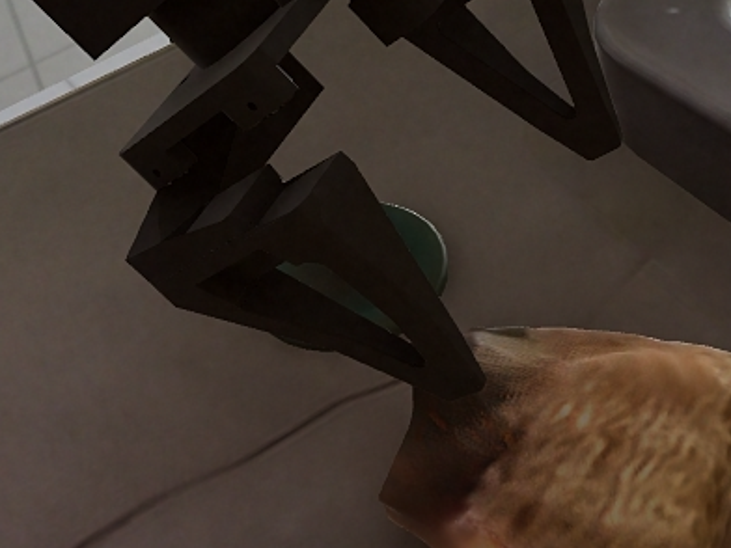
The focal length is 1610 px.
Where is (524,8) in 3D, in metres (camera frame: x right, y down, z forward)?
(0.066, -0.109, 0.658)

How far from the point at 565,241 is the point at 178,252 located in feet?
0.68

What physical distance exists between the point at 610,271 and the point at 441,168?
8.4cm

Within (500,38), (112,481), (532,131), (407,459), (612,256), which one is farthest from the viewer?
(500,38)

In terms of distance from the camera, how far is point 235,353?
21.38 inches

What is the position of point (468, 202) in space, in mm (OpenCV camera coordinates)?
(37, -26, 579)

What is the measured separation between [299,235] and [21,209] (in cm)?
28.2

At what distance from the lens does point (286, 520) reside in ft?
1.61

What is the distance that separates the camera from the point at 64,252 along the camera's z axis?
1.945ft

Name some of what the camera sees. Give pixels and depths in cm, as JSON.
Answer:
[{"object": "golden-brown sponge", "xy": [614, 479], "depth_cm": 41.9}]

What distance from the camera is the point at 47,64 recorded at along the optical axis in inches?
80.85

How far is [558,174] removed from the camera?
0.58m

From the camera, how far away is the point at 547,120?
0.46m

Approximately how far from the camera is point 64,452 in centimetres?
52.4

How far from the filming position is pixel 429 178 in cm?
59.1

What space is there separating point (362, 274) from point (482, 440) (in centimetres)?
9.2

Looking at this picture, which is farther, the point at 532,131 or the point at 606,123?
the point at 532,131

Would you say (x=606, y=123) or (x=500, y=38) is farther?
(x=500, y=38)
